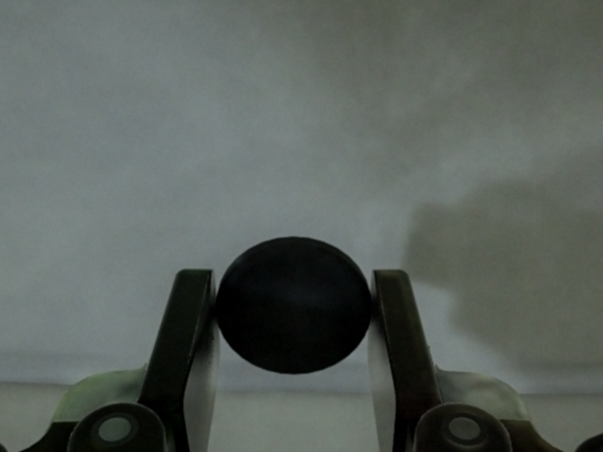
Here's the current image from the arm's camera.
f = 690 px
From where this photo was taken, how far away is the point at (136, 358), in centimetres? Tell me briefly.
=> Roughly 20.0 centimetres.
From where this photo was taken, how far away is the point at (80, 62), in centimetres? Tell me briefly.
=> Roughly 17.4 centimetres.
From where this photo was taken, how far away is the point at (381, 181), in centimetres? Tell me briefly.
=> Roughly 18.3 centimetres.
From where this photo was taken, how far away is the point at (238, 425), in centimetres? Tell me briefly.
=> Roughly 18.7 centimetres.
